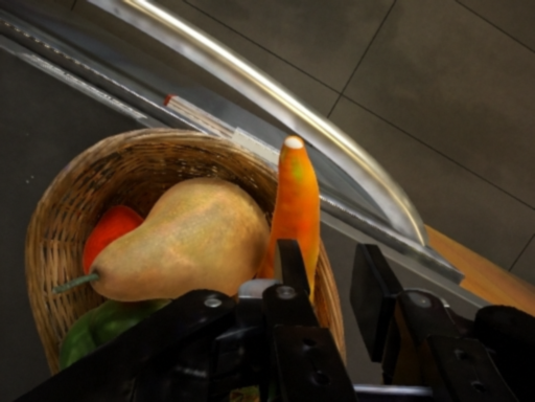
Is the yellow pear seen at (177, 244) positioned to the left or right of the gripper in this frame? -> left
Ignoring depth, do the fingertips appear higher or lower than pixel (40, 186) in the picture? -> lower
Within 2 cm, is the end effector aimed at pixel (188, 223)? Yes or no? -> no
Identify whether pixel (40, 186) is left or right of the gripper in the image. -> left
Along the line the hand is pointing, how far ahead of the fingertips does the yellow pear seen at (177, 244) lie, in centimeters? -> 5.2 cm
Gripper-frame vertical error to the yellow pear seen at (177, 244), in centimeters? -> 1.1 cm down
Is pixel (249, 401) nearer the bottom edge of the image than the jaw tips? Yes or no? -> yes
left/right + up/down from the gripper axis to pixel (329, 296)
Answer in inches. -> 0.6 in right, then 2.0 in down
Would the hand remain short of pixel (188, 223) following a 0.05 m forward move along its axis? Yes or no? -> yes
